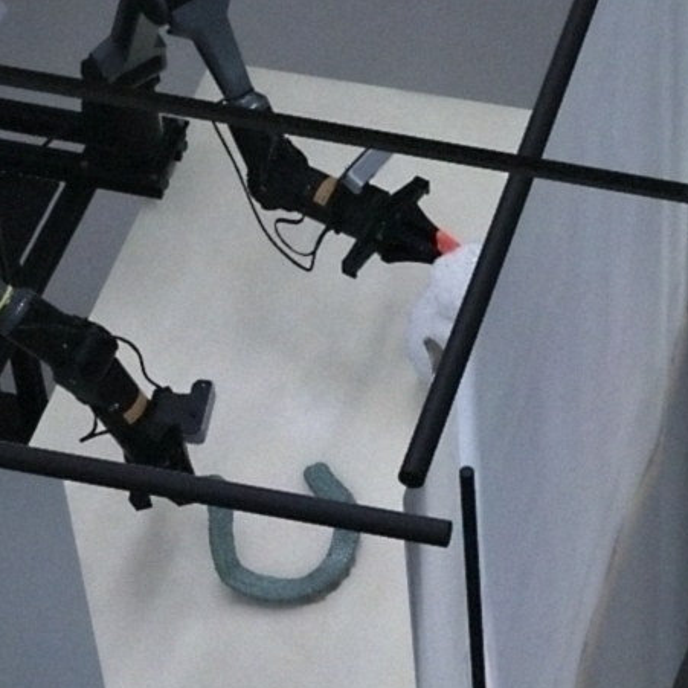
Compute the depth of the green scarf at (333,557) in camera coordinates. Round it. 3.6 m
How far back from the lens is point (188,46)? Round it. 5.4 m
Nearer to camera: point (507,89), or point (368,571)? point (368,571)
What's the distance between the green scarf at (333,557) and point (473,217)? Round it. 0.6 m
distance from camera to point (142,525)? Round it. 3.7 m
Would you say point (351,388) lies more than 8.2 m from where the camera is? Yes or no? no
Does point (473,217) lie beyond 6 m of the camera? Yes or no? no
